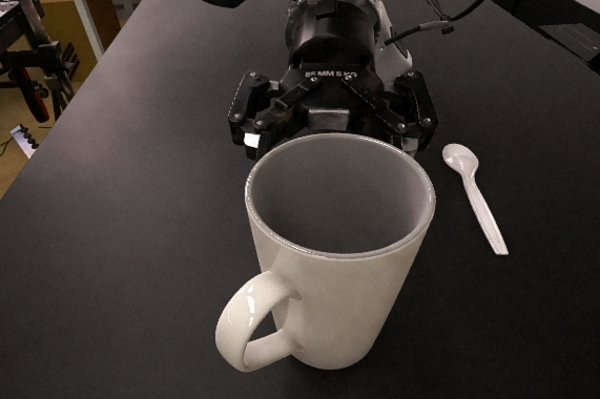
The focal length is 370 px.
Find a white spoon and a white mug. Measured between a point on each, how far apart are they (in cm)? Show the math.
White spoon: pixel (468, 160), depth ≈ 35.2 cm
White mug: pixel (324, 228), depth ≈ 24.5 cm
Gap across the image ≈ 16.3 cm
Depth gap = 35.2 − 24.5 = 10.7 cm
Total distance = √(gap across the image² + depth gap²) = √(16.3² + 10.7²) = 19.5 cm
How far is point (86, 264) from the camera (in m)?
0.311
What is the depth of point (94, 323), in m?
0.271
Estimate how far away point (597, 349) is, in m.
0.233
